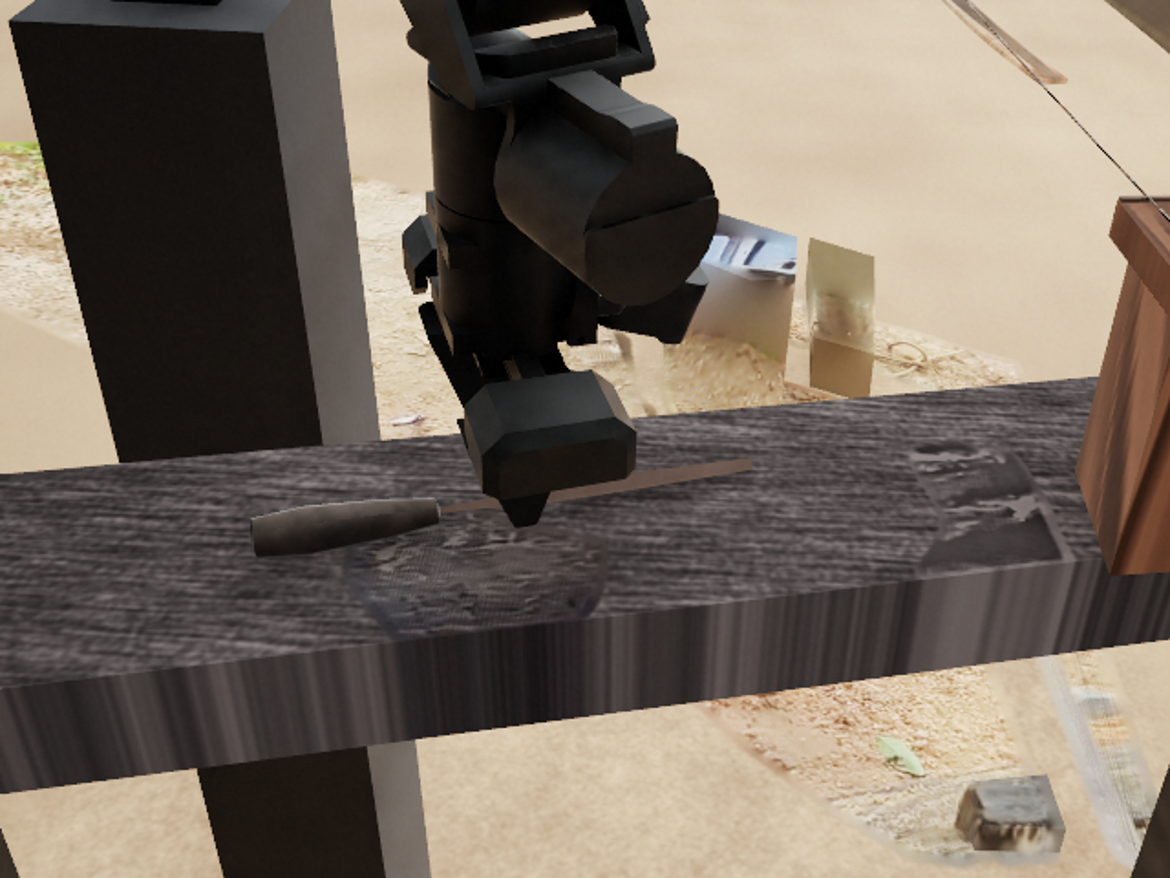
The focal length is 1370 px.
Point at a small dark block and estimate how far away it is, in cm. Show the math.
Location: (1024, 813)
Opposite edges: (963, 821), (1060, 812)
Size in pixels = sqrt((1060 - 963)^2 + (821 - 812)^2) = 97 px
Real size: about 10.8 cm
Depth = focal length * real size / size in pixels = 1370 * 10.8 / 97 = 152.5 cm
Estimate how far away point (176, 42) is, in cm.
75.5
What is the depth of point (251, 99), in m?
0.773
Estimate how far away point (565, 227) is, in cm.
46.4
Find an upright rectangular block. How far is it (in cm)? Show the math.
Location: (843, 346)
Opposite edges: (808, 318), (875, 318)
Size in pixels = 875 - 808 = 67 px
Real size: about 12.0 cm
Depth = focal length * real size / size in pixels = 1370 * 12.0 / 67 = 245.4 cm
